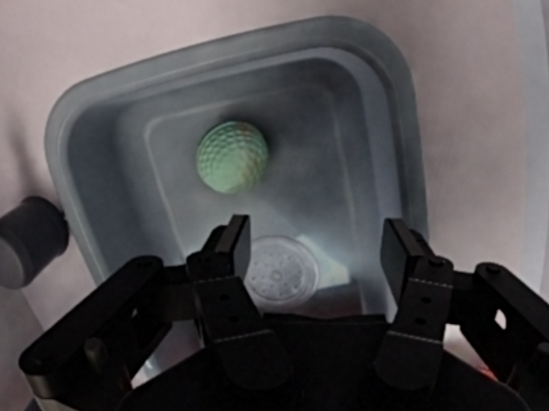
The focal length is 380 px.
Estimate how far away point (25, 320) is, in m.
0.19
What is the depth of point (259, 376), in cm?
5.8
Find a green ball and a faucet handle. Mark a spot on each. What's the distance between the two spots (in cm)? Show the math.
Green ball: pixel (234, 150), depth ≈ 18.8 cm
Faucet handle: pixel (11, 264), depth ≈ 13.7 cm
Offset across the image ≈ 11.4 cm
Depth offset = 18.8 - 13.7 = 5.1 cm
Straight-line distance = √(offset across the image² + depth offset²) = √(11.4² + 5.1²) = 12.5 cm
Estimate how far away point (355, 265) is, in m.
0.25
